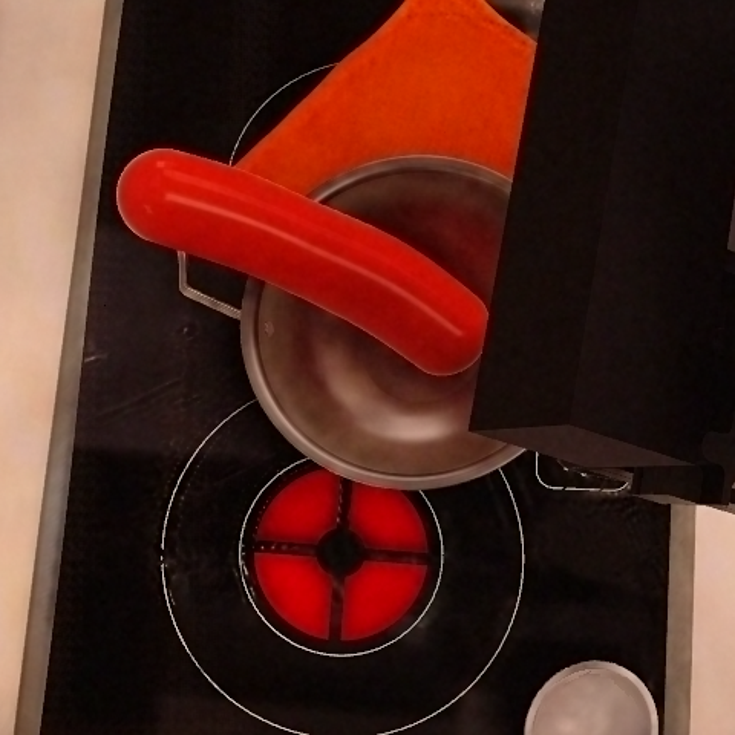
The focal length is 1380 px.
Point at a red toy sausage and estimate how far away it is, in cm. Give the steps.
Pixel: (172, 189)
Edge pixels: (287, 292), (328, 206)
Size in pixels = sqrt((328 - 287)^2 + (292 - 206)^2) = 95 px
True size ≈ 2.6 cm
Distance = focal length * true size / size in pixels = 1380 * 2.6 / 95 = 37.8 cm
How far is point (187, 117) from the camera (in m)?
0.44
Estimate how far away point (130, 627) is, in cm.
40.9
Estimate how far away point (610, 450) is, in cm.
21.2
